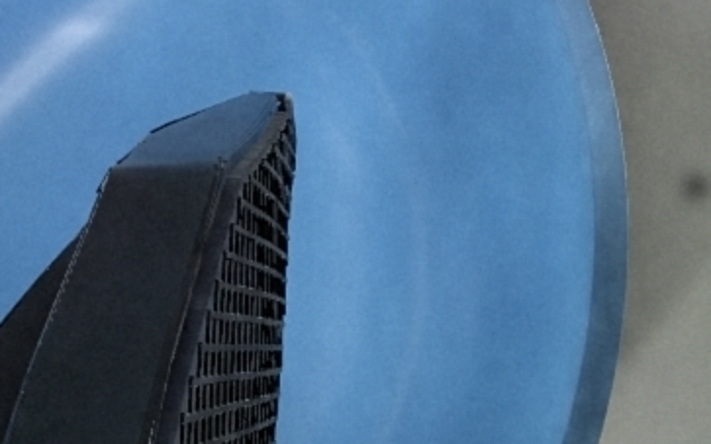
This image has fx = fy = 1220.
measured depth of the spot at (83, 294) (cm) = 6.7
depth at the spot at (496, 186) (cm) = 14.5
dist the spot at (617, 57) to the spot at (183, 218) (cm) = 10.7
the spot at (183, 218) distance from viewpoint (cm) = 7.2
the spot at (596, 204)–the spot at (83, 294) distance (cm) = 5.0
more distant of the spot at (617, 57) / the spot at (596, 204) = spot at (617, 57)
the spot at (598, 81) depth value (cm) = 10.5
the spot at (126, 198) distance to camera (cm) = 7.4
